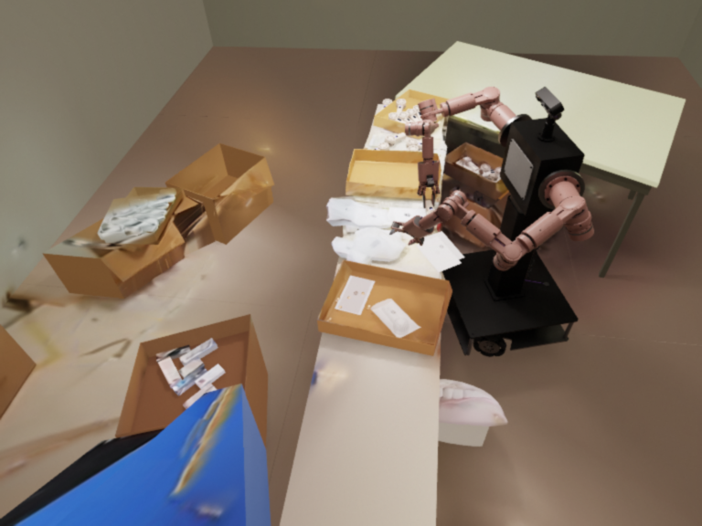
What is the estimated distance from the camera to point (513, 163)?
2107 millimetres

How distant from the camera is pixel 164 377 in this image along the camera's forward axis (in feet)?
7.260

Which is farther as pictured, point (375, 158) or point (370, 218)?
point (375, 158)

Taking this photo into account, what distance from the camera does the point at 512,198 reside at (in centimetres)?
223.4

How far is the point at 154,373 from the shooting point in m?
2.231

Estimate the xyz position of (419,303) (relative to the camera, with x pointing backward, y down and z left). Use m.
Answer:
(-1.935, 0.160, -0.268)

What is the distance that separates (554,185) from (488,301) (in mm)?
862

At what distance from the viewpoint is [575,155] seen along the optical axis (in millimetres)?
1891

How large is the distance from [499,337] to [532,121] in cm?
111.5

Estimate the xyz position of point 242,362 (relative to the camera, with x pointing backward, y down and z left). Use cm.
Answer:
(-225.2, 45.8, 49.6)

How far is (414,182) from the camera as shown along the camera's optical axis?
2489mm

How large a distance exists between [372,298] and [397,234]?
36.6cm

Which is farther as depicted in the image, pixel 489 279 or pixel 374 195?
pixel 489 279

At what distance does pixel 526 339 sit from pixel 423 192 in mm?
1046

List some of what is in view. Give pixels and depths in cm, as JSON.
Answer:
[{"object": "small box", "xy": [177, 388], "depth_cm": 214.5}, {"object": "brown cardboard box", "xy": [409, 297], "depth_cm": 196.0}]

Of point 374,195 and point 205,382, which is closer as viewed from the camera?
point 205,382

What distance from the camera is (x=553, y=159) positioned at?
188.3 cm

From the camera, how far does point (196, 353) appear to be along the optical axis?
226.2cm
